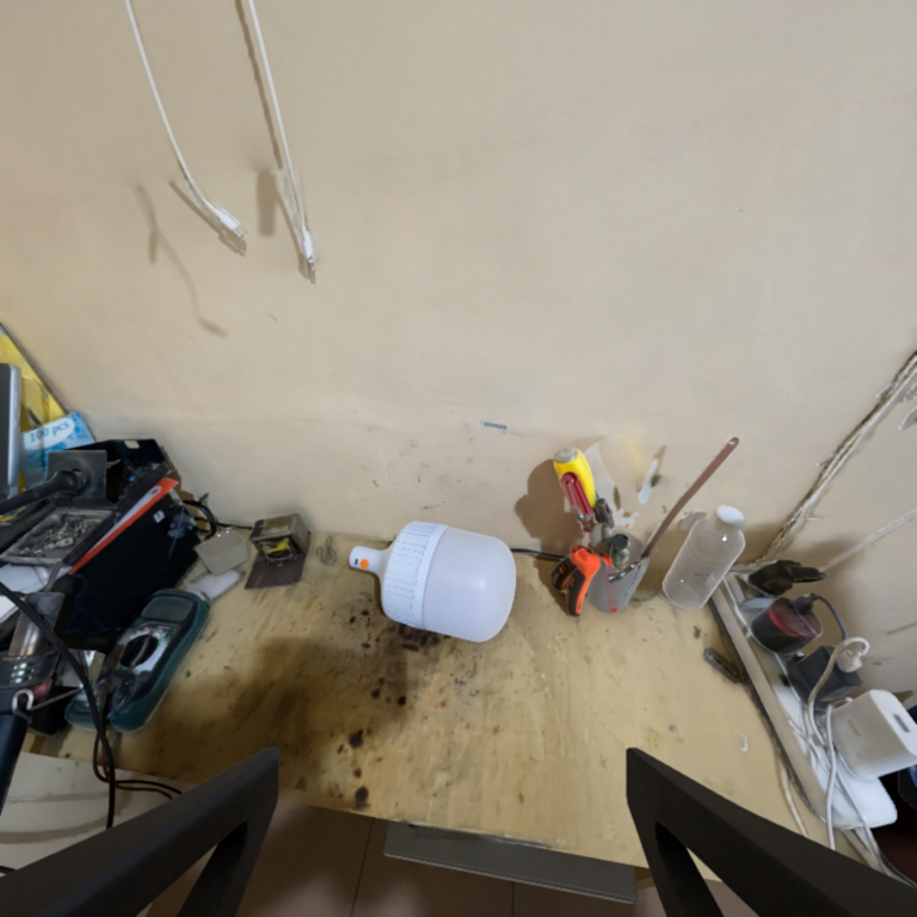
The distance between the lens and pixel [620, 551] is 0.414 metres.
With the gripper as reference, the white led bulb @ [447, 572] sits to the left.
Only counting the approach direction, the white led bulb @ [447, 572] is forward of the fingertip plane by 0.331 metres.
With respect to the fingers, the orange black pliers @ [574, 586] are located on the right.
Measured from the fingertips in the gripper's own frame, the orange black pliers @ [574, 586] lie 0.146 metres right, 0.080 metres down and 0.379 metres forward.
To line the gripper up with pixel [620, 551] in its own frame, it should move 0.176 metres right and 0.019 metres down.
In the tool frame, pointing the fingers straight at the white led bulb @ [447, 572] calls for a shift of 0.011 metres left and 0.048 metres down.
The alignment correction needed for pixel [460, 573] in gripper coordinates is 0.004 metres right and 0.048 metres down.
